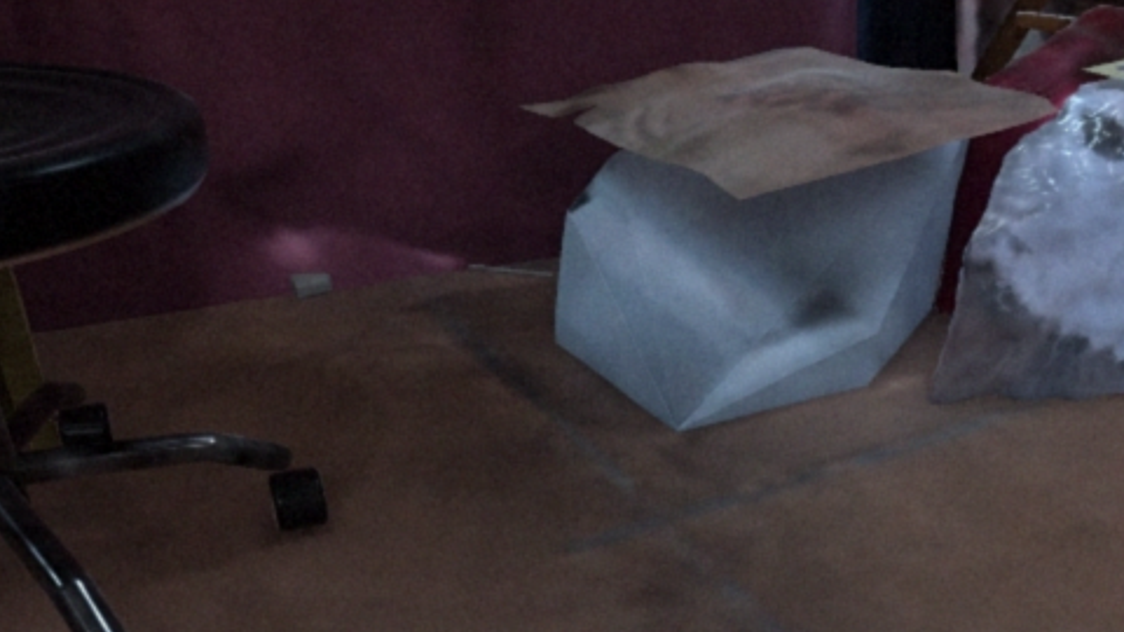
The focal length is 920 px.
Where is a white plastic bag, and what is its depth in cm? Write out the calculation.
Pixel: (1118, 296)
Edge pixels: (1059, 110), (1068, 399)
Apparent size = √((1068 - 1059)² + (399 - 110)²) = 289 px
Real size ≈ 28.0 cm
Depth = focal length · real size / apparent size = 920 · 28.0 / 289 = 89.1 cm
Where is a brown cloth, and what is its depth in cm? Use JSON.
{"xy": [846, 108], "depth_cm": 81.1}
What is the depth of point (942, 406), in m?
0.905
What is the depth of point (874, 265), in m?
0.918
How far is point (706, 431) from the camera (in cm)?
84.1
